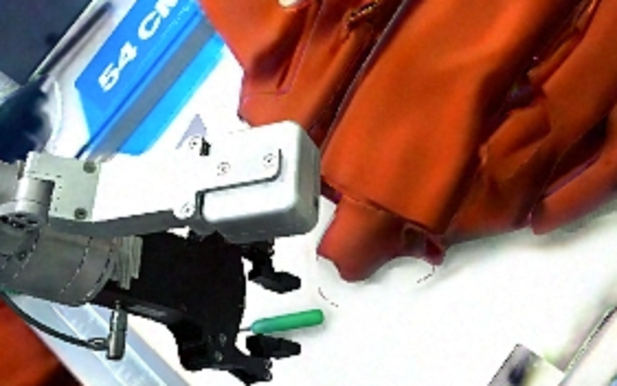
### Of the point at (383, 143) and the point at (207, 352), which one is farther from the camera? Answer in JSON.
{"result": "point at (383, 143)"}

### How far does the orange fabric @ (444, 62) lie from the point of view of this shot? Give it in centimeters. No need to be exact. Answer in JSON.
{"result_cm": 52}

### Looking at this photo, is the point at (3, 139) farther from the camera than the point at (552, 358)? Answer in JSON.
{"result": true}

### What's the depth to the point at (80, 284)? Give it in centimeters. No need to be exact. Answer in JSON.
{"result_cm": 36}

### The point at (446, 222) is less than 24 cm from camera, true? Answer in JSON.
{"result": false}

### What's the camera's distance to the point at (424, 341)? Give it in centimeters. No need to be exact. Answer in JSON.
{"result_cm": 52}

### If I drew a straight line from the orange fabric @ (444, 62) to the point at (207, 352), how long would it be? Give it in centimeters. No need to be exact. Answer in JSON.
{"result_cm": 25}

